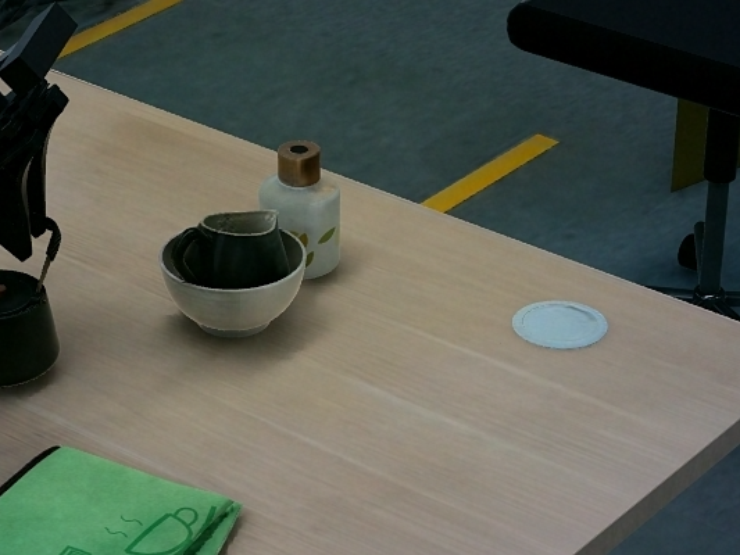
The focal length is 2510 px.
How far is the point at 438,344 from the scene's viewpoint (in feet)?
6.538

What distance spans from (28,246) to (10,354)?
0.093 m

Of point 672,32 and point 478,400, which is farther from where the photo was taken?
point 672,32

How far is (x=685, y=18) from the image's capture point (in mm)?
3107

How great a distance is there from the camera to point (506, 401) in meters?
1.920

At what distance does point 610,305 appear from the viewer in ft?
6.723

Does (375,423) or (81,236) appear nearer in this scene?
(375,423)

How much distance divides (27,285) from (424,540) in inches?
15.61

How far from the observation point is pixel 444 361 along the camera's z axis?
77.60 inches

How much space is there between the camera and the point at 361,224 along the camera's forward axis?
2168 millimetres

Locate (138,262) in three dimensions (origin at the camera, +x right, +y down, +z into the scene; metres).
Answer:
(-0.194, -0.012, 2.104)

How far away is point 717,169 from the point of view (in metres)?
3.256

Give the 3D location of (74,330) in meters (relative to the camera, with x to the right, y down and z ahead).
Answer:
(-0.236, 0.043, 2.006)

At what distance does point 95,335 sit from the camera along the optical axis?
2.001m

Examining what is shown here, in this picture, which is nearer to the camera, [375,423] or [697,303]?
[375,423]

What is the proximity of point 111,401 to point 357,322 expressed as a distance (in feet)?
0.732

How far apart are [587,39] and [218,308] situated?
122.8 cm
